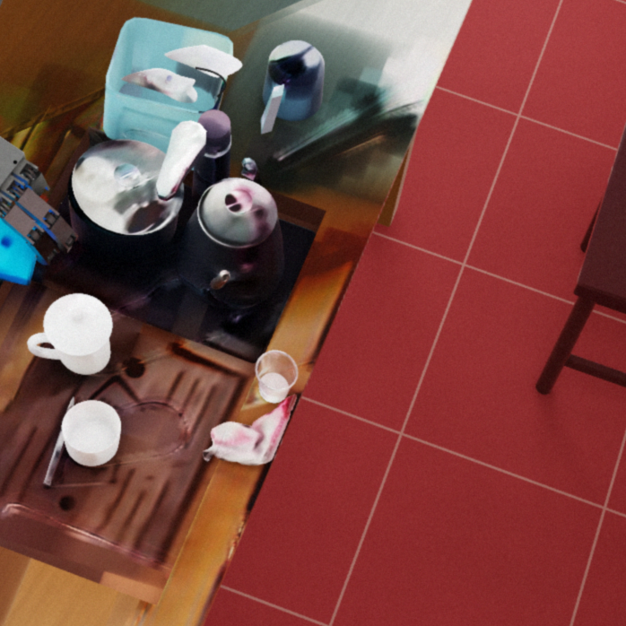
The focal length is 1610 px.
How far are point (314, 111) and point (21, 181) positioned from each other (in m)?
0.498

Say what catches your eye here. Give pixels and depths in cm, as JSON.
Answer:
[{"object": "black kettle", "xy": [239, 289], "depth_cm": 227.4}, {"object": "black pot", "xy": [123, 167], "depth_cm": 226.9}, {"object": "clear plastic cup", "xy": [272, 381], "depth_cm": 221.6}]

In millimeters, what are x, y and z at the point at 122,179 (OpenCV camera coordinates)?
(-267, -186, 2259)

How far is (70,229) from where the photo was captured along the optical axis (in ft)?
7.251

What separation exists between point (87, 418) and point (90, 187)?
0.327 m

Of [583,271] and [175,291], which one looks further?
[583,271]

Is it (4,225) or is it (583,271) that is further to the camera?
(583,271)

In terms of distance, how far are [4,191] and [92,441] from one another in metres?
0.359

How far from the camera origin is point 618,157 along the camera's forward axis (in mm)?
2849

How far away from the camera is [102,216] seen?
88.92 inches

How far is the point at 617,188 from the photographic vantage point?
2.815 m

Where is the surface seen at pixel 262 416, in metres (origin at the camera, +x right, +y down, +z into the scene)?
(-0.069, 0.140, 2.187)

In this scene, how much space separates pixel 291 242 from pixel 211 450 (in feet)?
1.213

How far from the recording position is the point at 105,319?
217.9 centimetres

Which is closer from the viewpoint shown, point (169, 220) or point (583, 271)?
point (169, 220)

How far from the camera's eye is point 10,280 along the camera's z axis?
2.261 metres

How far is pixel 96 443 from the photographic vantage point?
2206mm

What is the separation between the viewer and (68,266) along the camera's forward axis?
232.5cm
